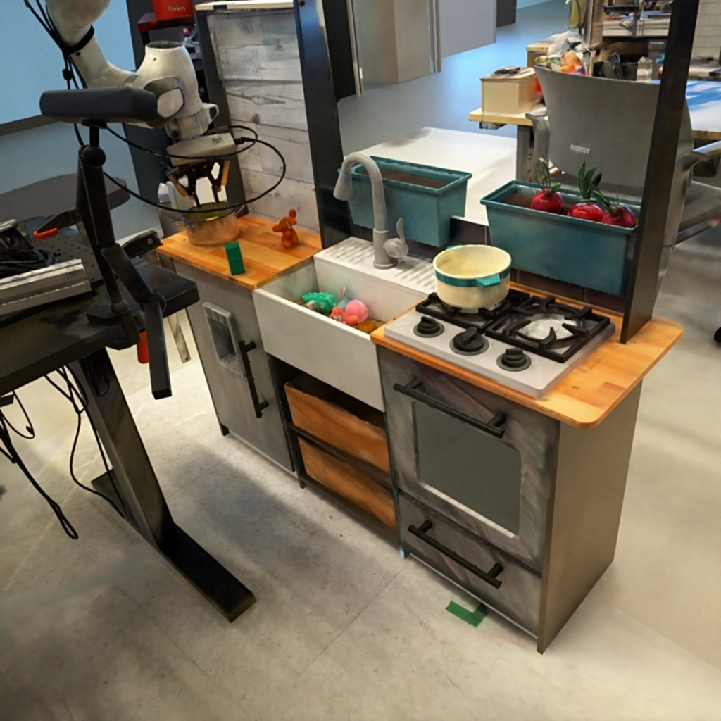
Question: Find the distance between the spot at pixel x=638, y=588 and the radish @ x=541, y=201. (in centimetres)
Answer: Approximately 78.3 centimeters.

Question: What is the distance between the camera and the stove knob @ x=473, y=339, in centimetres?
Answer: Estimated at 95.8 centimeters.

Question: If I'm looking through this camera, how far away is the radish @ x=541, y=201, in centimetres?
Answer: 101.3 centimeters.

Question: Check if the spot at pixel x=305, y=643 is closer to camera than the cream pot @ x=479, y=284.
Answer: nope

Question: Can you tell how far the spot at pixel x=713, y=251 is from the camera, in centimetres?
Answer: Maybe 242.7 centimeters.

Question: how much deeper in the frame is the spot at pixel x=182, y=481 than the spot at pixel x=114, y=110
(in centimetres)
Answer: 101.2 centimeters, approximately.

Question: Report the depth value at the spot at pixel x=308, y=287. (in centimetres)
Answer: Depth: 137.6 centimeters.

